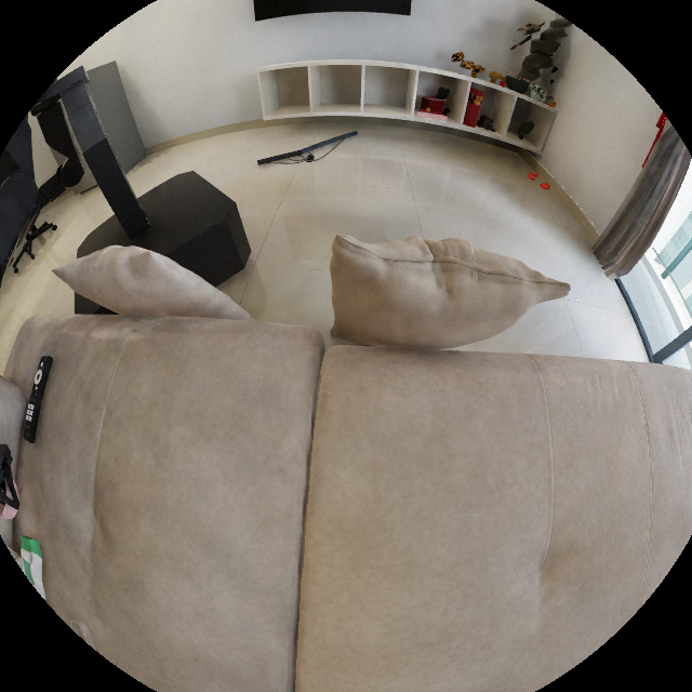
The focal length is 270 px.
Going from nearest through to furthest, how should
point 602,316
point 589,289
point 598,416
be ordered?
point 598,416
point 602,316
point 589,289

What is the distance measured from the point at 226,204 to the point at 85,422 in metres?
0.690

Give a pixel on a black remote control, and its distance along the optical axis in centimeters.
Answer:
(45,364), 26.9 centimeters

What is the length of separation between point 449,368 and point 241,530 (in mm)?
293

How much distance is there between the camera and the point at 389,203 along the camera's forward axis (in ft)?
3.508

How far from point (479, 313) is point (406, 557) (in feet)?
0.857

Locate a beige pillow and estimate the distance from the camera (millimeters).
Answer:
(444, 314), 256 millimeters

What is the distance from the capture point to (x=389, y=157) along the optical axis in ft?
4.408

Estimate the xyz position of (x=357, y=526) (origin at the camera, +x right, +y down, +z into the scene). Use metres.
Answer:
(0.011, 0.180, 0.230)

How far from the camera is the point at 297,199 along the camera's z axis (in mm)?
1087

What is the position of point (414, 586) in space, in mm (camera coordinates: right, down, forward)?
(71, 248, 196)

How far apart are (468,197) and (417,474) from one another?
1.372 meters

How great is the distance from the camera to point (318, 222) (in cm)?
99.7

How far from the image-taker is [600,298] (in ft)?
2.800

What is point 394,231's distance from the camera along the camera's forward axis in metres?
0.969

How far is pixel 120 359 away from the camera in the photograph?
29.3 cm

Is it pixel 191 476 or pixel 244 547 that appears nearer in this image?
pixel 244 547

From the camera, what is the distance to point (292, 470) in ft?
0.799

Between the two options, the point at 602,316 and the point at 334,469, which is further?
the point at 602,316

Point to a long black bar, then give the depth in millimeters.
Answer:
(266, 161), 1293 millimeters
